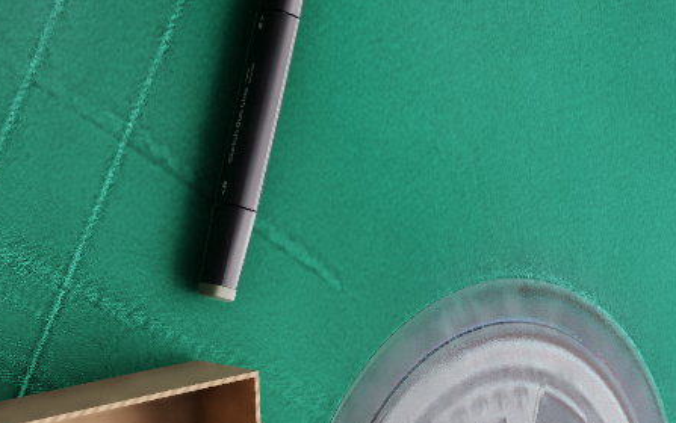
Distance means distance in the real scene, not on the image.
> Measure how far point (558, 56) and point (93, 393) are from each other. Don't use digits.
thirty centimetres
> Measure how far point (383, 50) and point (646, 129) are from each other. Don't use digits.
seventeen centimetres
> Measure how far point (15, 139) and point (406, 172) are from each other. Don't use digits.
twenty centimetres
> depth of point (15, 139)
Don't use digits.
seventy-nine centimetres
